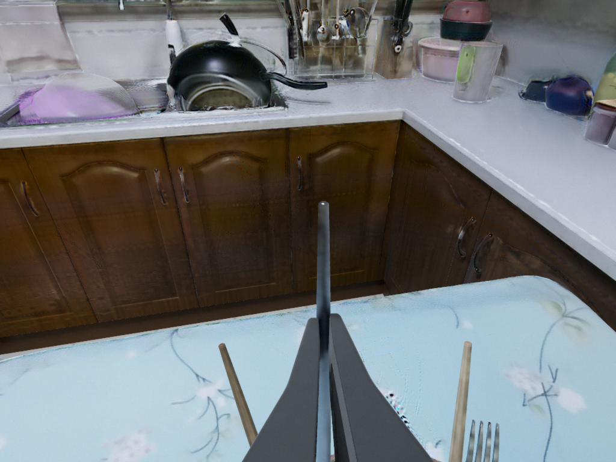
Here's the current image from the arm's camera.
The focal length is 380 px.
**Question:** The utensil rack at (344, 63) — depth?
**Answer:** Around 1.457m.

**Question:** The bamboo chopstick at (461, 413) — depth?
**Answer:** Around 0.207m.

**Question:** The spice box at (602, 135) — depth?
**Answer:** Around 0.918m.

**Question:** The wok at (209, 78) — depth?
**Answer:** Around 1.091m.

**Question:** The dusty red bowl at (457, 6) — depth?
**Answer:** Around 1.373m.

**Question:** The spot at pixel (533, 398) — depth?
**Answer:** Around 0.434m.

